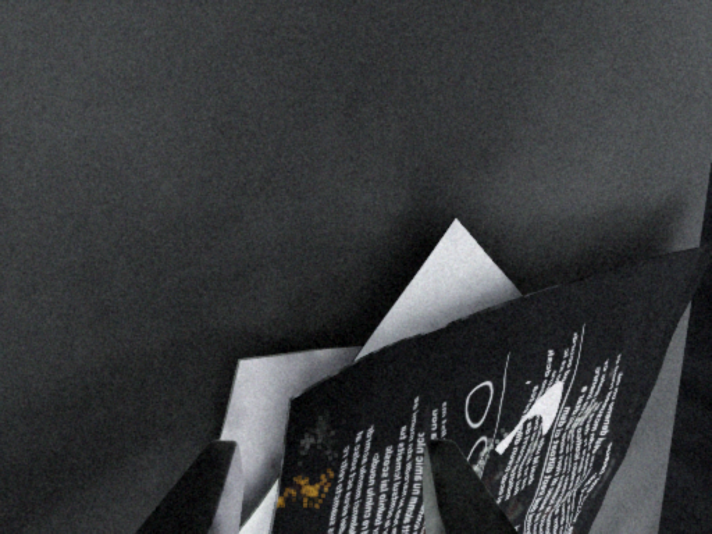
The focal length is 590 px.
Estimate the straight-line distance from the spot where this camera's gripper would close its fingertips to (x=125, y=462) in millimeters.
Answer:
33

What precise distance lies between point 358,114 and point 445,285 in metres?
0.038

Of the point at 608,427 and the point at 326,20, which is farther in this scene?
the point at 608,427

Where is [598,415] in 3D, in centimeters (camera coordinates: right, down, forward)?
(7.0, 4.2, 17.0)

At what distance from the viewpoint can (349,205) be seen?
0.333 feet

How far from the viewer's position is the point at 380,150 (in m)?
0.101

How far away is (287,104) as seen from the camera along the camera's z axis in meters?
0.085

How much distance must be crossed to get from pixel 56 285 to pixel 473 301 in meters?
0.078

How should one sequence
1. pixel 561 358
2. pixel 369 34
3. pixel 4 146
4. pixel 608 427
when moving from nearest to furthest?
pixel 4 146
pixel 369 34
pixel 561 358
pixel 608 427

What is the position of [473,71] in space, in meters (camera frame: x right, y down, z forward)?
(0.021, -0.035, 0.107)

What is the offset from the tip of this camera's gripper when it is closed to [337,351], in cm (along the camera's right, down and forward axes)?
(0.0, -1.5, 1.7)

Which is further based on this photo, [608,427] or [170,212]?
[608,427]

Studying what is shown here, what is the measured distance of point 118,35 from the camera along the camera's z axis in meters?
0.068

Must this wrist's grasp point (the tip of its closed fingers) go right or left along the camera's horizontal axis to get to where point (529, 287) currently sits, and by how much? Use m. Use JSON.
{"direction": "right", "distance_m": 0.048}

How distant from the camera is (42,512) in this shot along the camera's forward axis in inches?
3.48

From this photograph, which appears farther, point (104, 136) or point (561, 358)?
point (561, 358)

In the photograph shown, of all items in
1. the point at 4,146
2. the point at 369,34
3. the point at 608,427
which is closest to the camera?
the point at 4,146

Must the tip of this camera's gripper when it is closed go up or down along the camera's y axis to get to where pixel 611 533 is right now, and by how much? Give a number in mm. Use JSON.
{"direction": "down", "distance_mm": 118}

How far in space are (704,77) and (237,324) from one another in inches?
5.88

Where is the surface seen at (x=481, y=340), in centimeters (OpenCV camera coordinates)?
(2.5, 1.4, 11.6)

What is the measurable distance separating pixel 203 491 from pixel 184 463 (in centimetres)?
2.8

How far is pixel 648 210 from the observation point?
180 millimetres

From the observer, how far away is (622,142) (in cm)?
15.2

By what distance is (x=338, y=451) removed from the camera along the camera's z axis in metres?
0.097

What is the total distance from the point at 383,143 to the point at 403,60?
0.014m

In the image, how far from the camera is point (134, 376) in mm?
88

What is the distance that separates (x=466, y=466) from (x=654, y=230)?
140 millimetres
